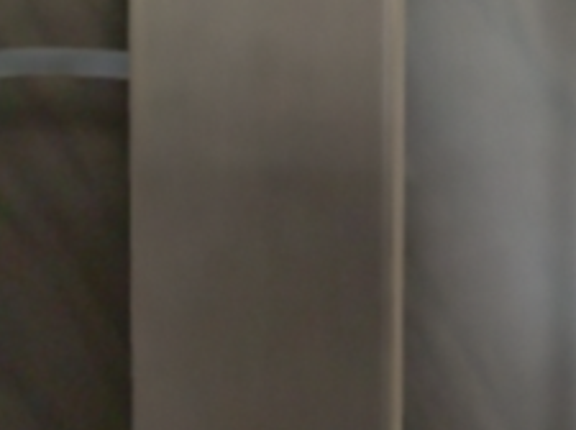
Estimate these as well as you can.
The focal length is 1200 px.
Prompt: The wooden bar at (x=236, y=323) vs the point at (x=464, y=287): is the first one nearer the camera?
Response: Yes.

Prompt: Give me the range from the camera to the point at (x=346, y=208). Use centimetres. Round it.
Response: ~11 centimetres.

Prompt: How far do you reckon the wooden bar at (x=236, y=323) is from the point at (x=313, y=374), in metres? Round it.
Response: ~0.01 metres.

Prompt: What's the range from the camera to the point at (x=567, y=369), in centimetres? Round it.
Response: ~14 centimetres.

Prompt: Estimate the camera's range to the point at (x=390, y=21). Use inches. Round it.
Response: ~5 inches.

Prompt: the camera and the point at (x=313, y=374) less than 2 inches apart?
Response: No.

